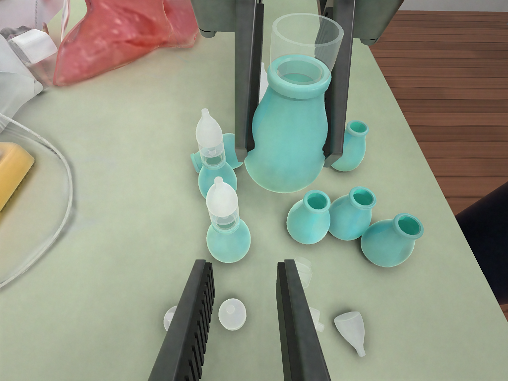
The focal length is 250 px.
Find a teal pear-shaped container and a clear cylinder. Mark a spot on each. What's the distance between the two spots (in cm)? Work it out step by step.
Teal pear-shaped container: at (345, 223), depth: about 20.1 cm
Clear cylinder: at (296, 36), depth: about 8.0 cm
Difference in the image plane: about 9.8 cm
Depth difference = 20.1 - 8.0 = 12.1 cm
Straight-line distance = sqrt(difference in the image plane^2 + depth difference^2) = sqrt(9.8^2 + 12.1^2) = 15.6 cm
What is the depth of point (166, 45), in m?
0.391
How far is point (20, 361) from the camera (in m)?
0.172
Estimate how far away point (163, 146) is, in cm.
28.4
